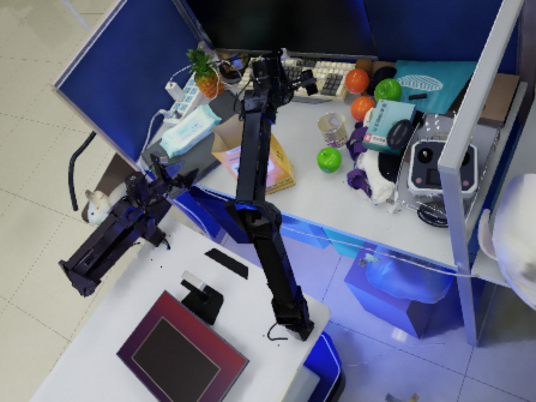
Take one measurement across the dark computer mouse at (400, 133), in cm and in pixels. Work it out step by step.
True size ≈ 8.6 cm
Edge pixels: (388, 146), (411, 123)
Apparent size = sqrt((411 - 388)^2 + (146 - 123)^2) = 33 px
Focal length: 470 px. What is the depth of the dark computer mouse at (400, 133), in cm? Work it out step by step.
Depth = focal length * true size / apparent size = 470 * 8.6 / 33 = 122.5 cm
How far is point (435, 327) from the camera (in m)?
1.790
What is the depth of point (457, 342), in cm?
173.4
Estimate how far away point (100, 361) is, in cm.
142.4
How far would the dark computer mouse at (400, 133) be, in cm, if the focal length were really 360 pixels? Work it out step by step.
Depth = focal length * true size / apparent size = 360 * 8.6 / 33 = 93.8 cm
